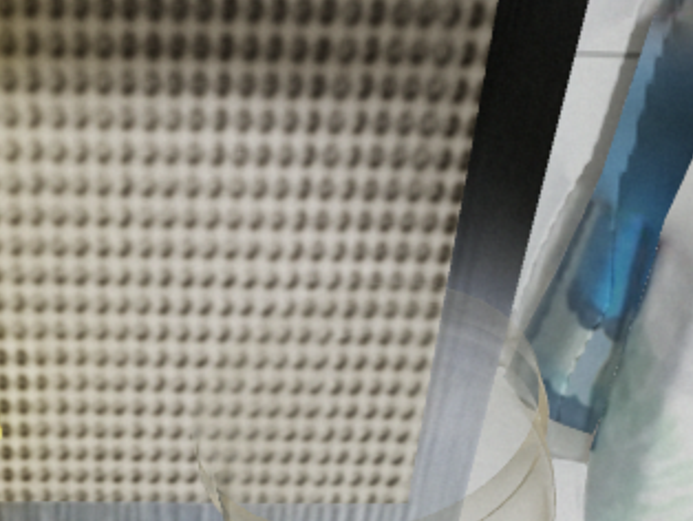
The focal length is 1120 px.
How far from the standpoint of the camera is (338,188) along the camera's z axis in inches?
7.64

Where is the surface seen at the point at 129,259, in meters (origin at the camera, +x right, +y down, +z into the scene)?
(-0.039, 0.000, 0.198)

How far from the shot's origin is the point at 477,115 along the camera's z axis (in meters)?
0.190

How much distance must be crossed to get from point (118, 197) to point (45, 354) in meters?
0.039

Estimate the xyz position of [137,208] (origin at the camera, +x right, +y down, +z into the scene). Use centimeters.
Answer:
(-3.6, -0.9, 19.2)

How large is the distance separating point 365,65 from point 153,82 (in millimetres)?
34

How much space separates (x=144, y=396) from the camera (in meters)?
0.218

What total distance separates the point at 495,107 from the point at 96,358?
0.288 ft

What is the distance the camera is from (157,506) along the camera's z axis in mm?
238

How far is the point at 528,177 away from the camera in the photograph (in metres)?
0.198

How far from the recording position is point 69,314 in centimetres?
20.4

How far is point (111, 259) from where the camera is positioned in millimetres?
198

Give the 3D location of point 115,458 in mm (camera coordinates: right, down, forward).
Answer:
(-48, 41, 227)

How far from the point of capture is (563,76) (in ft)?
0.615

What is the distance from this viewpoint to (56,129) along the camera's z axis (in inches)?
7.14
